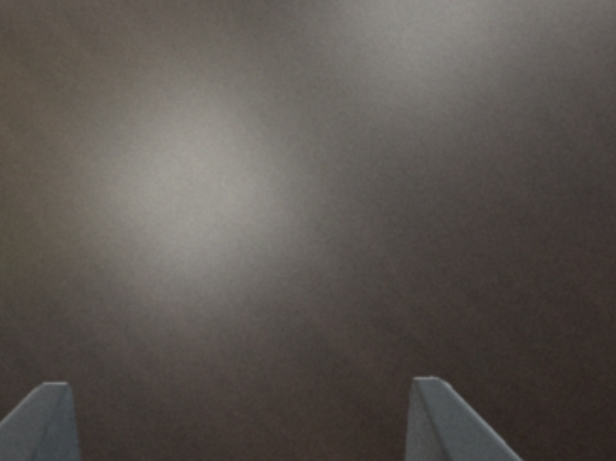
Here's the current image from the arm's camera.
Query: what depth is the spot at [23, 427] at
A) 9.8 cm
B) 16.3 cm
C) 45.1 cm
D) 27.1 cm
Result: A
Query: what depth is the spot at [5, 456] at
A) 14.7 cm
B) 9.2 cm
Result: B
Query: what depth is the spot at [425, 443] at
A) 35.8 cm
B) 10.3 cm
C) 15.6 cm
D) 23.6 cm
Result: B
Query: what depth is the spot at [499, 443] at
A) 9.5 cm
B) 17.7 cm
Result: A
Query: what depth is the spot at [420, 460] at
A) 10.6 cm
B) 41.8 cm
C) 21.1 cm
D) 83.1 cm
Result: A
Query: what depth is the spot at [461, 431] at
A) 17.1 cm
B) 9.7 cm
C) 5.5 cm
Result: B
